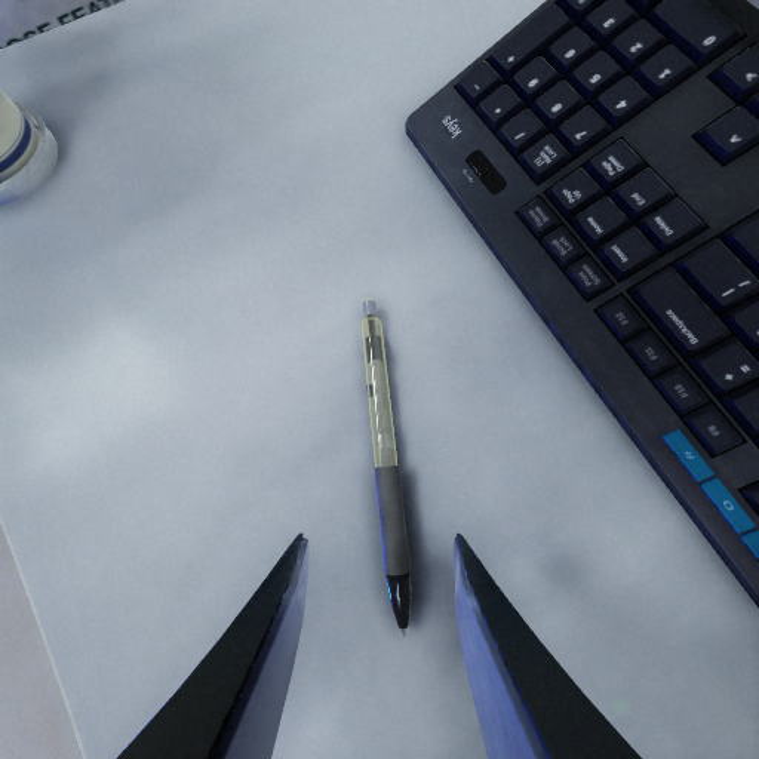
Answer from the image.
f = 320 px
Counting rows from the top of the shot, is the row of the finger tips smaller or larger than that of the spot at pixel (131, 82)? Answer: Larger.
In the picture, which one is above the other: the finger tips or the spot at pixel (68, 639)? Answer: The finger tips.
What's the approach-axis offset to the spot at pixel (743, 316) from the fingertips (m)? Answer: Approximately 0.063 metres.
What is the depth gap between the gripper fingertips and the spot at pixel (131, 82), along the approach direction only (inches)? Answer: Approximately 7.9 inches.
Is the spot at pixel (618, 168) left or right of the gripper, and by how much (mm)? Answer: 108 millimetres to the right.
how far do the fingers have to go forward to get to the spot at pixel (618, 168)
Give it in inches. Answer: Approximately 4.4 inches.
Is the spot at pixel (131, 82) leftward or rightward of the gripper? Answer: Left.
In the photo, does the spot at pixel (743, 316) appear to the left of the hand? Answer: No.
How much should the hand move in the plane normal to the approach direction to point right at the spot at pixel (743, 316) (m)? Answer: 0.145 metres to the right, 0.052 metres up.
